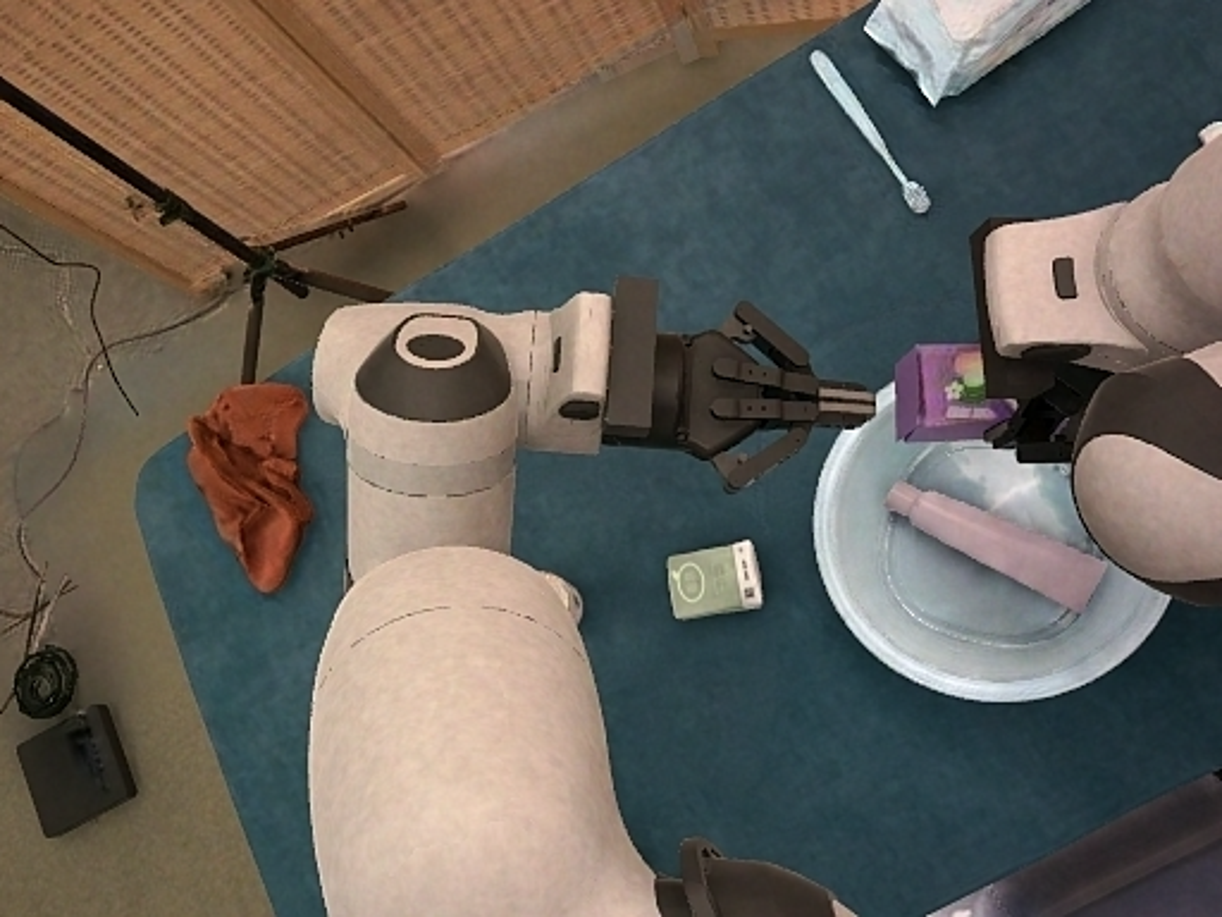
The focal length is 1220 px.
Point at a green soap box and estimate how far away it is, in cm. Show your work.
Pixel: (698, 595)
Edges: (670, 587), (758, 573)
Apparent size = √((758 - 670)² + (587 - 573)²) = 89 px
True size ≈ 7.4 cm
Distance from the camera = focal length × true size / apparent size = 1220 × 7.4 / 89 = 101.4 cm
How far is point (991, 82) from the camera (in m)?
1.05
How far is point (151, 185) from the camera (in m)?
1.62
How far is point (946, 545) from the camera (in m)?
0.97
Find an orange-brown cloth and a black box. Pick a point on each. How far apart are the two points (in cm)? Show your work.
Orange-brown cloth: pixel (256, 519), depth ≈ 114.3 cm
Black box: pixel (87, 743), depth ≈ 204.9 cm
Gap across the image ≈ 69.2 cm
Depth gap = 204.9 - 114.3 = 90.6 cm
Total distance = √(gap across the image² + depth gap²) = √(69.2² + 90.6²) = 114.0 cm
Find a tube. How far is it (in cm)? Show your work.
Pixel: (948, 521)
Edges: (892, 487), (1095, 588)
Apparent size = √((1095 - 892)² + (588 - 487)²) = 227 px
True size ≈ 16.9 cm
Distance from the camera = focal length × true size / apparent size = 1220 × 16.9 / 227 = 90.8 cm
